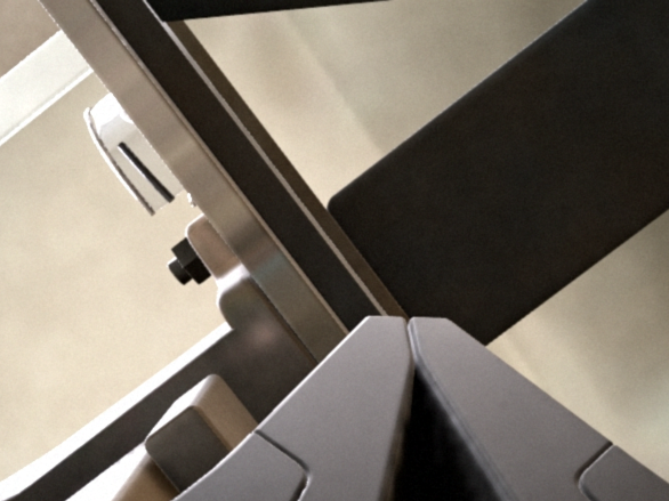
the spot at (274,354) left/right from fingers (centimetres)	left: 2.7
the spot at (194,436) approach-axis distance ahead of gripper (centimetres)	12.3
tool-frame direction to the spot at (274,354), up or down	down
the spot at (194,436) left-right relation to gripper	left
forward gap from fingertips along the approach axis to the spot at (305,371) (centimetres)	17.9
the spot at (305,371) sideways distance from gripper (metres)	left: 0.018
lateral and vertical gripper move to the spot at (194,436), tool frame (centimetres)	left: 4.4 and down: 9.0
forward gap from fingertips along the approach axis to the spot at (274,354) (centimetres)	18.1
